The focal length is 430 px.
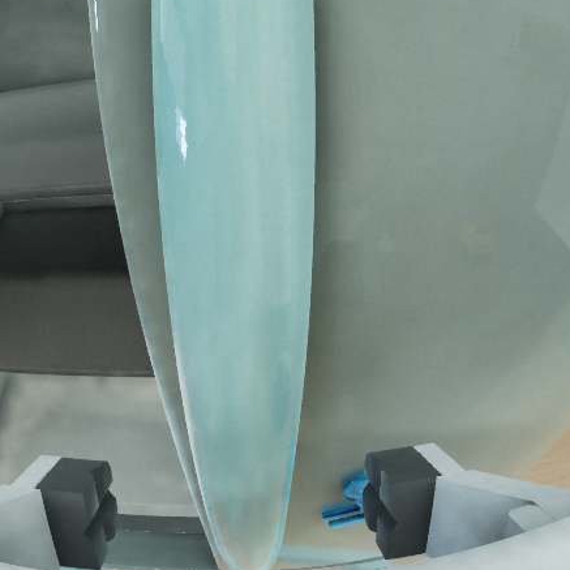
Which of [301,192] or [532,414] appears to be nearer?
[301,192]

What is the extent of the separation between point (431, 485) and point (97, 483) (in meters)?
0.062

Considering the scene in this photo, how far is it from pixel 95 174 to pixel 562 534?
0.155 meters

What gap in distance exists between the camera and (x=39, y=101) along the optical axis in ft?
0.701

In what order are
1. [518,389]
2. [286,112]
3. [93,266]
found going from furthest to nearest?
[93,266], [518,389], [286,112]

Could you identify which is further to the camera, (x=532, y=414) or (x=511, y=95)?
(x=532, y=414)

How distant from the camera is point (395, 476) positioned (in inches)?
2.79

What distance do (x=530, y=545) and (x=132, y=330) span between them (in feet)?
0.693

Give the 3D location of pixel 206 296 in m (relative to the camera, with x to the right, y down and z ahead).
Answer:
(-0.010, 0.001, 0.053)

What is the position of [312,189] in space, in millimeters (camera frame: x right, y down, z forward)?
(4, -12, 54)

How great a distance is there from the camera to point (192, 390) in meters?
0.064

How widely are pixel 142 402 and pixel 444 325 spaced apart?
0.260 metres

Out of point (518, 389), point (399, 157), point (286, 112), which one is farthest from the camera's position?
point (518, 389)

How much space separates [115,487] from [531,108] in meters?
0.289

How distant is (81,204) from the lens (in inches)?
12.12

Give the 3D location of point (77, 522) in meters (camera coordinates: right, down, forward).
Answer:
(-0.036, 0.042, 0.063)

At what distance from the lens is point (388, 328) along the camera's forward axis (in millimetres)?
95

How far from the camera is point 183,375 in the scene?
65mm

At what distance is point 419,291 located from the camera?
0.089 meters

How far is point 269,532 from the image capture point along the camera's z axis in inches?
3.91

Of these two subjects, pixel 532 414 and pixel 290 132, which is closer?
pixel 290 132

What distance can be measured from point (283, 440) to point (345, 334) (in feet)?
0.100

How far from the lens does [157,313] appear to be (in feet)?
0.283
